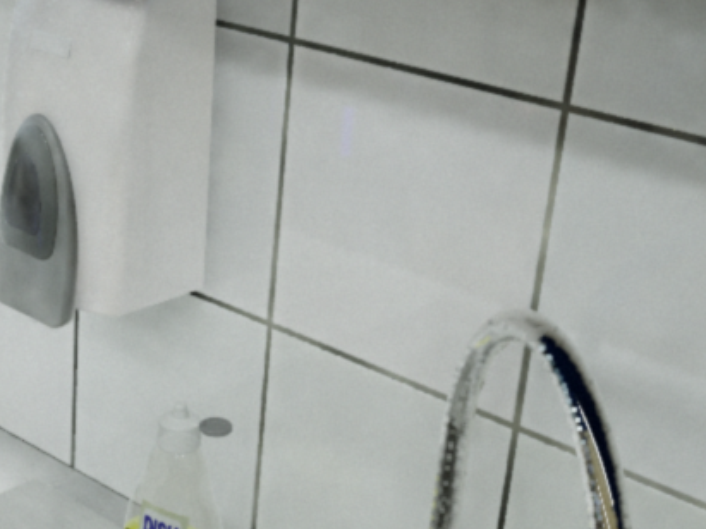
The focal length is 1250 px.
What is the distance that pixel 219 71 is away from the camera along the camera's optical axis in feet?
2.813

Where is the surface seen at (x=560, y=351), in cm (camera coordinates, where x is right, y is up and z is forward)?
(9.2, -3.8, 55.5)

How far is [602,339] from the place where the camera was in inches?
28.41

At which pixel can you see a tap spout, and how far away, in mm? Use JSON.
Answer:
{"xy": [578, 409], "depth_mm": 531}

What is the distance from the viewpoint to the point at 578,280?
2.371 feet

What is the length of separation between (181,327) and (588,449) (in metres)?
0.477

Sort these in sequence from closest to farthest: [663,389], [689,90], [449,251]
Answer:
[689,90] → [663,389] → [449,251]

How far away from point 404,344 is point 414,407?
43 millimetres

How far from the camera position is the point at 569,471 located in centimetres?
75.5

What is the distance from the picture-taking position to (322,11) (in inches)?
31.17

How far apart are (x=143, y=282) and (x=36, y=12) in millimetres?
195

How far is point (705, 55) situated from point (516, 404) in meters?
0.243

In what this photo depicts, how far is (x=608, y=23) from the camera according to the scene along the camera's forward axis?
2.216ft

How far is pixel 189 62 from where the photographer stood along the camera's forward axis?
83.9 cm

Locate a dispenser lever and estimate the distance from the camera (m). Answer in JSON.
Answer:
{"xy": [47, 268], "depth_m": 0.840}

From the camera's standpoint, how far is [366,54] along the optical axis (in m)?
0.778

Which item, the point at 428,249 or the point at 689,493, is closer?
the point at 689,493

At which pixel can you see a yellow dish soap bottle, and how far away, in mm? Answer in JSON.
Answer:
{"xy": [167, 509], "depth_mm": 843}

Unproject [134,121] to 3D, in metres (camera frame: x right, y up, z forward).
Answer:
(-0.142, 0.094, 0.813)

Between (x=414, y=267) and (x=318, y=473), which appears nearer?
(x=414, y=267)
